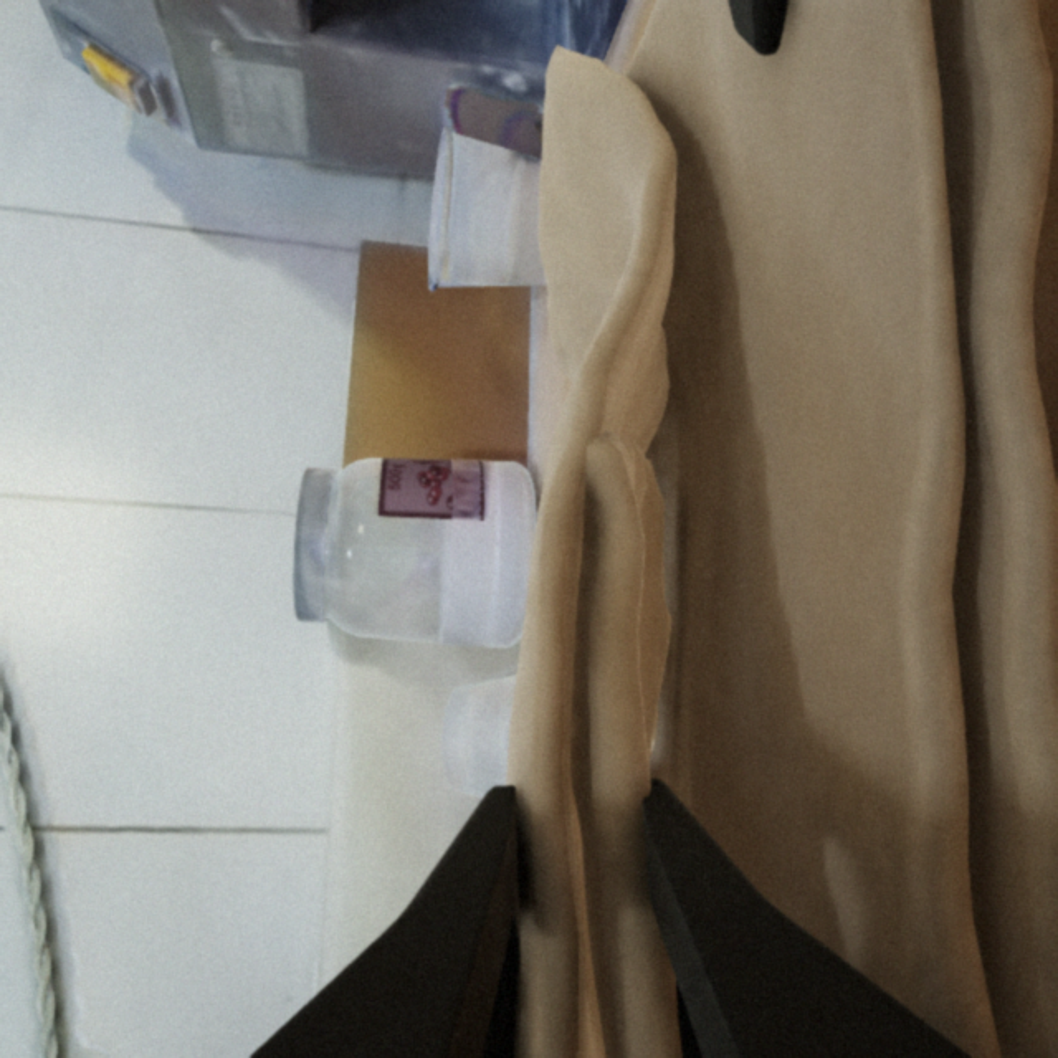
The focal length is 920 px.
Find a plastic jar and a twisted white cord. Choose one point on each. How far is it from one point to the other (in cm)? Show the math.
Plastic jar: pixel (424, 562), depth ≈ 63.3 cm
Twisted white cord: pixel (42, 972), depth ≈ 65.0 cm
Offset in the image plane ≈ 39.7 cm
Depth offset = 65.0 - 63.3 = 1.7 cm
Total distance = sqrt(offset in the image plane^2 + depth offset^2) = sqrt(39.7^2 + 1.7^2) = 39.7 cm
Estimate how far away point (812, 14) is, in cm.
12.5
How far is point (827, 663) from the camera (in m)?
0.119
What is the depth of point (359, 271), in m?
0.817
